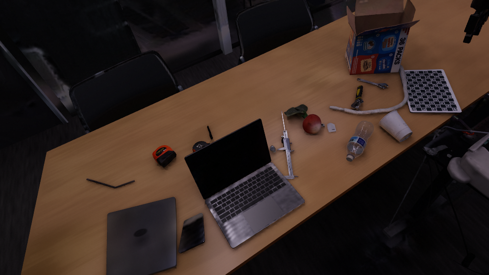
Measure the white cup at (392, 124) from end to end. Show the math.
Real span ≈ 13.0 cm
Edge pixels: (385, 115), (404, 140)
Span in the image = √((404 − 385)² + (140 − 115)²) = 31 px
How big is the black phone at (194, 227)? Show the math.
Real span ≈ 12.1 cm
Edge pixels: (191, 248), (197, 214)
Span in the image = √((197 − 191)² + (248 − 214)²) = 35 px
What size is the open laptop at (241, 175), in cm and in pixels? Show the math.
Real span ≈ 34.6 cm
Edge pixels: (221, 138), (268, 226)
Span in the image = √((268 − 221)² + (226 − 138)²) = 100 px
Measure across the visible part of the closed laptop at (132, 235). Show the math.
Real span ≈ 25.5 cm
Edge pixels: (106, 235), (177, 235)
Span in the image = 177 − 106 = 71 px
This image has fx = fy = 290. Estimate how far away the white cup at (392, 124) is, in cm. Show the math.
Distance = focal length × real span ÷ span in the image = 290 × 13.0 ÷ 31 = 121.6 cm
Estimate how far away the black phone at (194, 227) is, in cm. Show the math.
Distance = focal length × real span ÷ span in the image = 290 × 12.1 ÷ 35 = 100.3 cm
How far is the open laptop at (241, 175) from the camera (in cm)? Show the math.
Distance = focal length × real span ÷ span in the image = 290 × 34.6 ÷ 100 = 100.3 cm
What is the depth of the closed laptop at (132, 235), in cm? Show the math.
Distance = focal length × real span ÷ span in the image = 290 × 25.5 ÷ 71 = 104.2 cm
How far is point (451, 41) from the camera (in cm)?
156.5
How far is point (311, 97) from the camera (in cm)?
138.4
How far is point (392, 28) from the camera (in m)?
1.229
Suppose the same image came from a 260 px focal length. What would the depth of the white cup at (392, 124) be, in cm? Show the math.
Distance = focal length × real span ÷ span in the image = 260 × 13.0 ÷ 31 = 109.0 cm
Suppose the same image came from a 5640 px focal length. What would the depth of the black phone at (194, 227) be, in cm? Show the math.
Distance = focal length × real span ÷ span in the image = 5640 × 12.1 ÷ 35 = 1949.8 cm
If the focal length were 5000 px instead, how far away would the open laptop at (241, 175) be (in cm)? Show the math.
Distance = focal length × real span ÷ span in the image = 5000 × 34.6 ÷ 100 = 1730.0 cm
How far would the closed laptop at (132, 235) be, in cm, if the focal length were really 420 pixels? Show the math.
Distance = focal length × real span ÷ span in the image = 420 × 25.5 ÷ 71 = 150.8 cm
